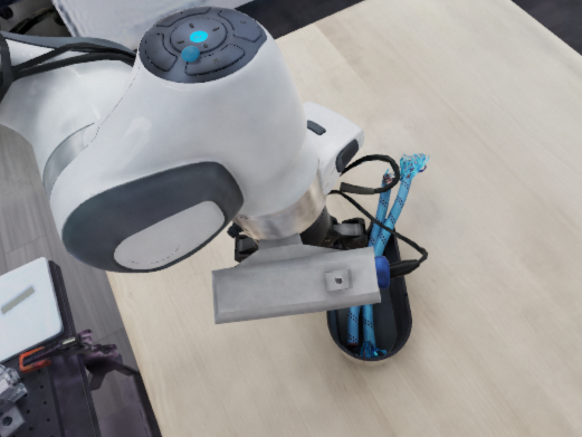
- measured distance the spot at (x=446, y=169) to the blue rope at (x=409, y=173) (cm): 12
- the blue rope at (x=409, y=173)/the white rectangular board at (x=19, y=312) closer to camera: blue rope
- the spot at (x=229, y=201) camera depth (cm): 31
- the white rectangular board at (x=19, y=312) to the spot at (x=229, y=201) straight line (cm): 67
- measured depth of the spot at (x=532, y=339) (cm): 58
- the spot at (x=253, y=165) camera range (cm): 30
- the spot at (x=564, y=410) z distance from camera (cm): 54
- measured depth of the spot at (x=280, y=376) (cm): 59
